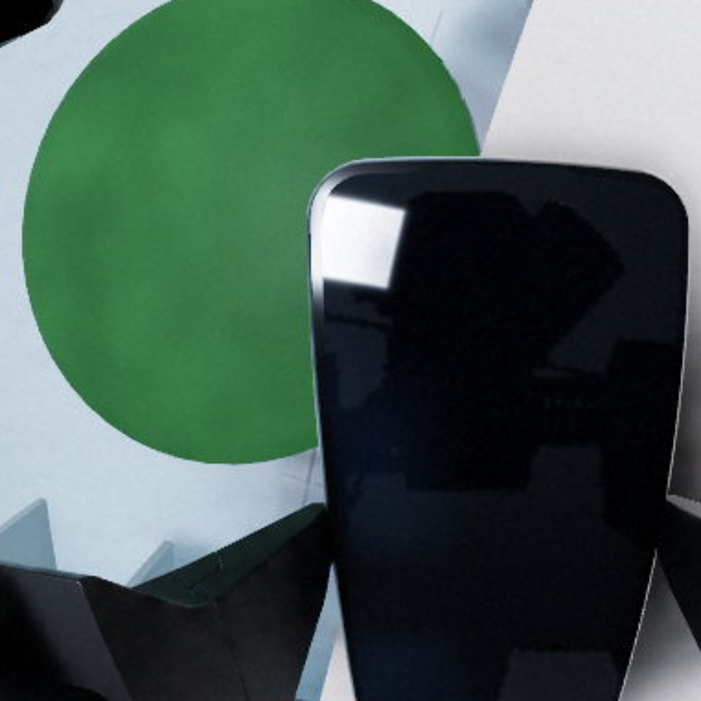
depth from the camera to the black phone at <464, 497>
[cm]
9.4 cm
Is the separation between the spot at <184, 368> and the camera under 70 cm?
yes
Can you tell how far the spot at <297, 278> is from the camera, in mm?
432 mm
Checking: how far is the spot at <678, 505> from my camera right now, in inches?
3.3 in
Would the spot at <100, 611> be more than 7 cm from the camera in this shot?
no
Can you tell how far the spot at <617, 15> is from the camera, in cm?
8.5 cm
